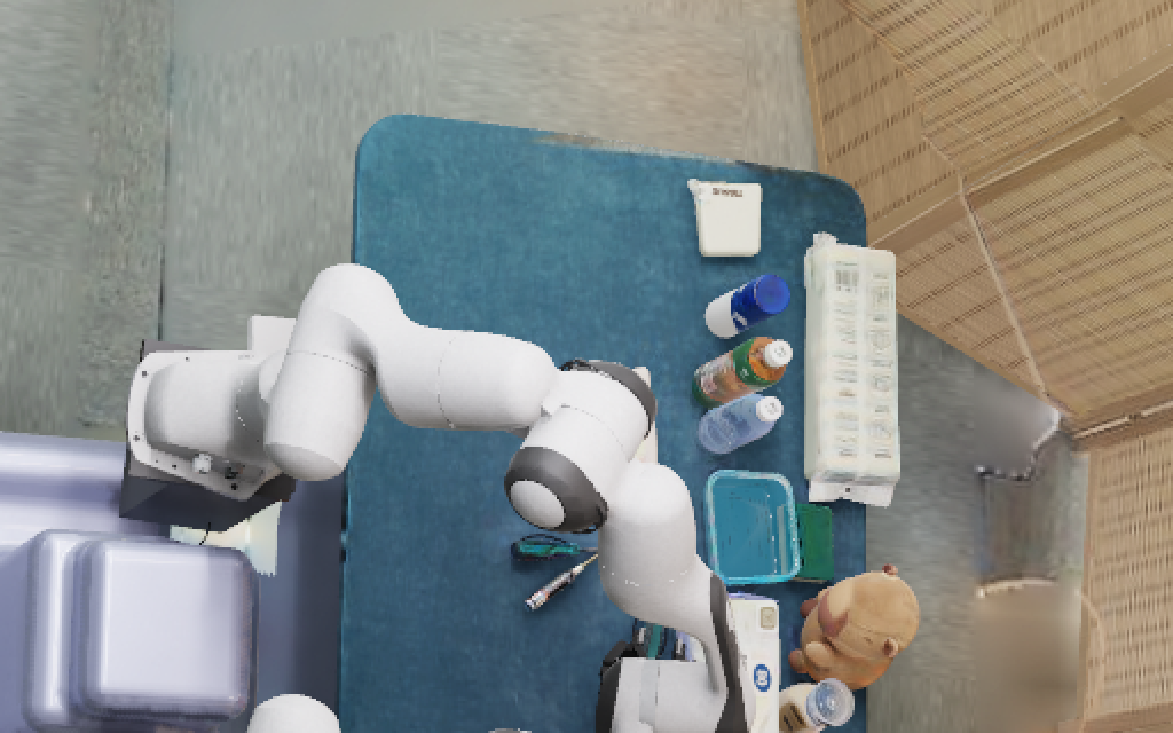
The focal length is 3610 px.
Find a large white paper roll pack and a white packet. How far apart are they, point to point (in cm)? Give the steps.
Large white paper roll pack: at (841, 395), depth ≈ 465.1 cm
White packet: at (722, 218), depth ≈ 468.6 cm
Offset across the image ≈ 27.5 cm
Depth offset = 468.6 - 465.1 = 3.5 cm
Distance = sqrt(offset across the image^2 + depth offset^2) = sqrt(27.5^2 + 3.5^2) = 27.7 cm
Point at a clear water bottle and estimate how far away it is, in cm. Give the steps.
Position in the image: (734, 422)
Edge pixels: (726, 404), (744, 444)
Apparent span = sqrt((744 - 726)^2 + (444 - 404)^2) = 44 px
Real span ≈ 5.5 cm
Depth = focal length * real span / apparent span = 3610 * 5.5 / 44 = 451.2 cm
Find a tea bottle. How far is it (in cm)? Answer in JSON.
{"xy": [711, 392], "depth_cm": 459.9}
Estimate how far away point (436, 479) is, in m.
4.49
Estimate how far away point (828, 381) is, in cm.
464.8
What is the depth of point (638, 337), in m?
4.63
